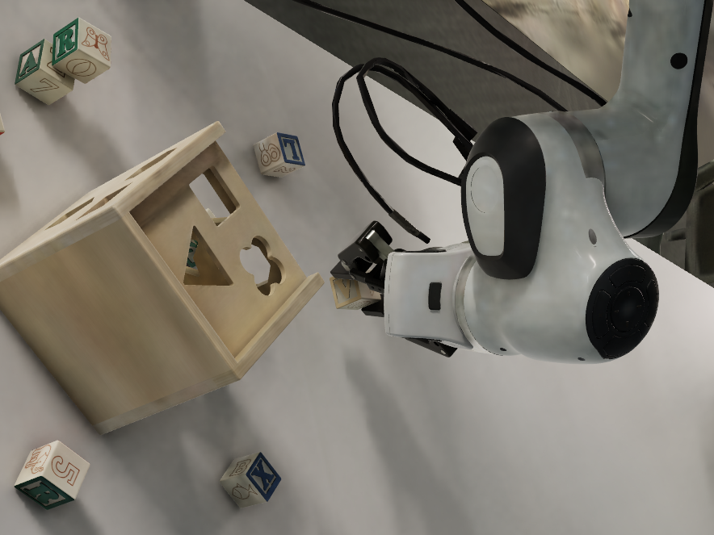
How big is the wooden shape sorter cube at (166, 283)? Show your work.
True size: about 18.8 cm
Edge pixels: (44, 364), (267, 218)
Apparent size = sqrt((267 - 44)^2 + (364 - 218)^2) = 267 px
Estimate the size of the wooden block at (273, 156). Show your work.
True size: about 4.2 cm
Edge pixels: (257, 161), (301, 148)
Apparent size = sqrt((301 - 257)^2 + (161 - 148)^2) = 46 px
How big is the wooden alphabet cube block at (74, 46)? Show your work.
True size: about 4.9 cm
Edge pixels: (53, 34), (110, 67)
Apparent size = sqrt((110 - 53)^2 + (67 - 34)^2) = 66 px
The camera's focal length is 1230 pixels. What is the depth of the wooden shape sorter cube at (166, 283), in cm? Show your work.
Distance from the camera = focal length * true size / apparent size = 1230 * 18.8 / 267 = 86.6 cm
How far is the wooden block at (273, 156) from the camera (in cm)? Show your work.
Distance from the camera = focal length * true size / apparent size = 1230 * 4.2 / 46 = 112.3 cm
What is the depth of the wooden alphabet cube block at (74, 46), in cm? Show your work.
Distance from the camera = focal length * true size / apparent size = 1230 * 4.9 / 66 = 91.3 cm
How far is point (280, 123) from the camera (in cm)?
117.9
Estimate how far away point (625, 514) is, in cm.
155.0
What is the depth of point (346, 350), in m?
1.164
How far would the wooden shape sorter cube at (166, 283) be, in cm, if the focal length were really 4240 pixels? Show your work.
Distance from the camera = focal length * true size / apparent size = 4240 * 18.8 / 267 = 298.5 cm
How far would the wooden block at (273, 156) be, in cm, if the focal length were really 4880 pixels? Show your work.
Distance from the camera = focal length * true size / apparent size = 4880 * 4.2 / 46 = 445.6 cm
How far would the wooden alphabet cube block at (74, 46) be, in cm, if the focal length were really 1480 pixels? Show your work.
Distance from the camera = focal length * true size / apparent size = 1480 * 4.9 / 66 = 109.9 cm
